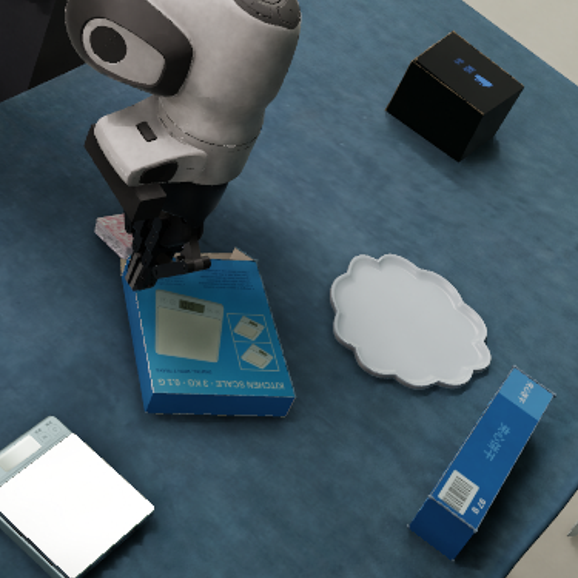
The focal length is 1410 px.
Q: How far into the scene is the black box at pixel (429, 104), counting from the camera, in feet?
A: Roughly 5.7 feet.
Q: would the blue box at pixel (452, 497) be more than 0.1 feet across
Answer yes or no.
A: Yes.
Q: Compute the depth of the kitchen scale at pixel (90, 512) in camera coordinates. [feet]
A: Roughly 3.8 feet.
Q: At what distance from the camera does the blue box at pixel (452, 497) appear, in feet?
A: Roughly 4.2 feet.
